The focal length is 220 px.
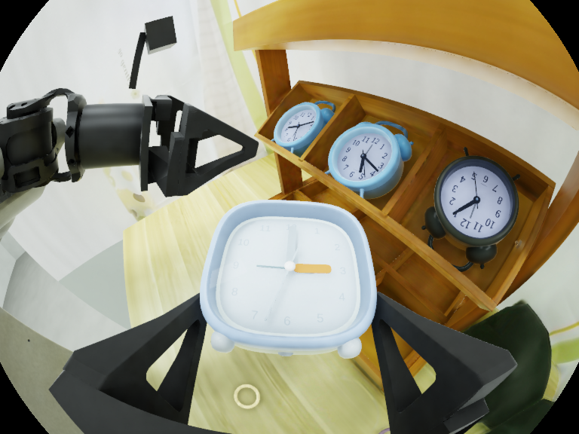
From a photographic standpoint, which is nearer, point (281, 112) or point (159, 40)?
point (159, 40)

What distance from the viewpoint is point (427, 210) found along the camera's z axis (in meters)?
0.182

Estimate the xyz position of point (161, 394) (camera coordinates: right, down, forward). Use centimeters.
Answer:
(-5.8, 8.1, 6.7)

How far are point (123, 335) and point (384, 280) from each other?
0.369m

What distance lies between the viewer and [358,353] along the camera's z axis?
0.085 meters

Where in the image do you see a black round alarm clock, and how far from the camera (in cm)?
(482, 204), 14.4 cm

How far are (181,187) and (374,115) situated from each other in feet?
0.874

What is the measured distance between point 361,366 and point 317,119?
0.362 metres

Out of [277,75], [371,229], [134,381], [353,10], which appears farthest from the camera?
[371,229]

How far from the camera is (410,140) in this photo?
0.788ft

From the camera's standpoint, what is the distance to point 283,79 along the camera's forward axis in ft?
1.079

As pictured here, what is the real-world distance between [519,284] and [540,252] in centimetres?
4.0

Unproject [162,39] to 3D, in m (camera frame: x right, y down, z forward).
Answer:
(-0.095, -0.132, 0.110)

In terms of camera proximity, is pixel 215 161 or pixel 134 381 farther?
pixel 215 161

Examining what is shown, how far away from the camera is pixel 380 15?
0.290 feet

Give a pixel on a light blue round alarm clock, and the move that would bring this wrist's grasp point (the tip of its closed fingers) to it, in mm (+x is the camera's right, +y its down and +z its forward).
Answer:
(353, 163), offset (72, -106, 129)

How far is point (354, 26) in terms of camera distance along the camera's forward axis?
0.352ft

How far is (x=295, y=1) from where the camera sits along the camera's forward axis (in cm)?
13.1

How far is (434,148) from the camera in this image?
184mm

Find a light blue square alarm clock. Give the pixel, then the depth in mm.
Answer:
(259,276), 107 mm
